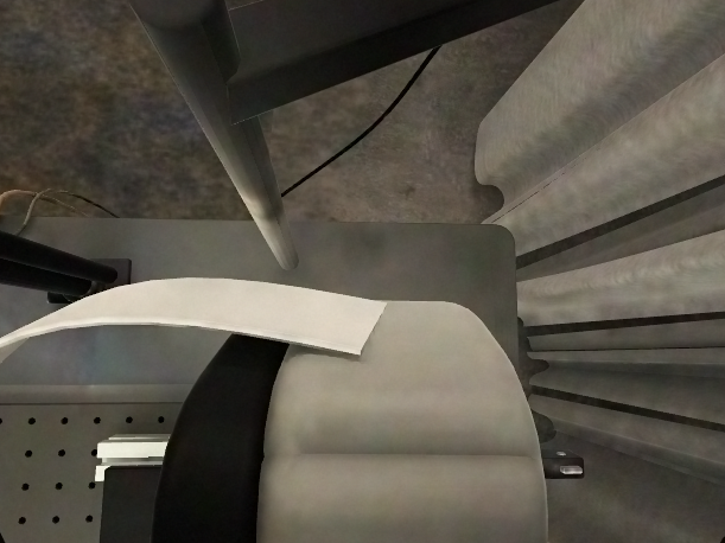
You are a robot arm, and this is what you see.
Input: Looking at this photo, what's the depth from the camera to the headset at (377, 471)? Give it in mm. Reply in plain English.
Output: The z-distance from the camera to the headset at (377, 471) is 71 millimeters.
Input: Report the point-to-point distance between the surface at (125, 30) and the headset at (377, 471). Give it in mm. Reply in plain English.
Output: The direct distance between the surface at (125, 30) and the headset at (377, 471) works out to 1829 millimeters.
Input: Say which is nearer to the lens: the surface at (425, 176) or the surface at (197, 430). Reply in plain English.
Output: Between the surface at (425, 176) and the surface at (197, 430), the one more in the foreground is the surface at (197, 430).
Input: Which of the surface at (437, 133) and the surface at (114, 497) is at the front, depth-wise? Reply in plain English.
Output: Looking at the surface at (437, 133) and the surface at (114, 497), the camera sits closer to the surface at (114, 497).
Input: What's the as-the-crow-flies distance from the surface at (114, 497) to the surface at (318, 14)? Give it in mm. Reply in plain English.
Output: Between the surface at (114, 497) and the surface at (318, 14), the distance is 342 millimeters.
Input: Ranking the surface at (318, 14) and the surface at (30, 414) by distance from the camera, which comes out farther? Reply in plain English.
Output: Comparing how far the surface at (318, 14) and the surface at (30, 414) are from the camera, the farther is the surface at (30, 414).
